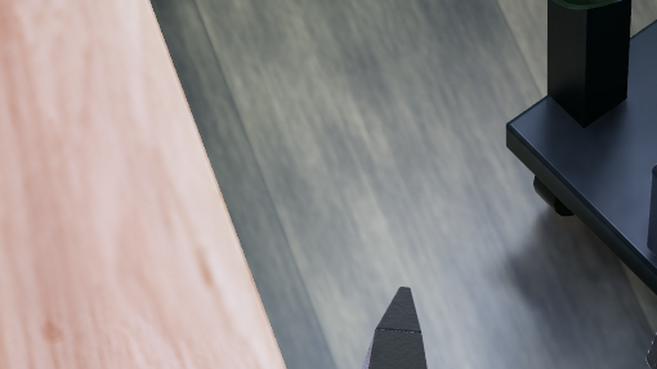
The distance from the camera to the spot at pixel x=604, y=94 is 1.77 m.
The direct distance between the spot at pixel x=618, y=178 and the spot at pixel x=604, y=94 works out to 0.06 m.
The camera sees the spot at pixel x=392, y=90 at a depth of 1.98 m.
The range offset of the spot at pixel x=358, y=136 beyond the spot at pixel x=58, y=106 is 1.08 m.
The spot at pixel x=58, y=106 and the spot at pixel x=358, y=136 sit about 1.08 m from each other.
